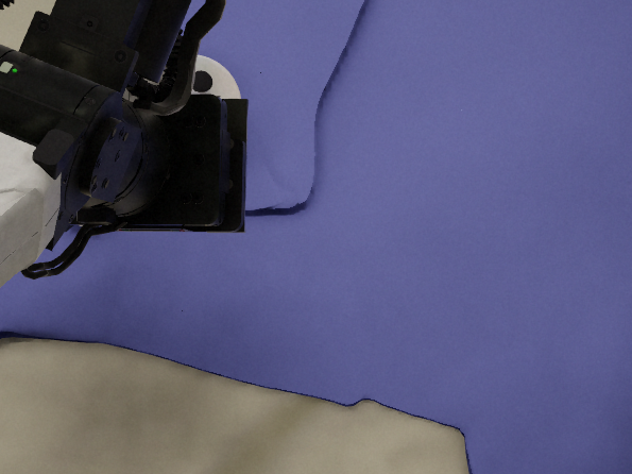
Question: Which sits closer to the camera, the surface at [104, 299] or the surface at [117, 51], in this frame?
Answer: The surface at [117, 51]

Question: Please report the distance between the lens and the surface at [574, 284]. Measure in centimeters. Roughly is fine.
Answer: About 126 cm

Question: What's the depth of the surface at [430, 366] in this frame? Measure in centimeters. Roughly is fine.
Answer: About 123 cm

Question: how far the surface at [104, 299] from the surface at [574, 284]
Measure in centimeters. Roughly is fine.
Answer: About 27 cm

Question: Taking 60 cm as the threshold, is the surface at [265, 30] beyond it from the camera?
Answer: Yep

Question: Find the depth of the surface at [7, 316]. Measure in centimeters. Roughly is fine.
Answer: About 122 cm

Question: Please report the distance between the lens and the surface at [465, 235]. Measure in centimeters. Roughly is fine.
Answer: About 127 cm

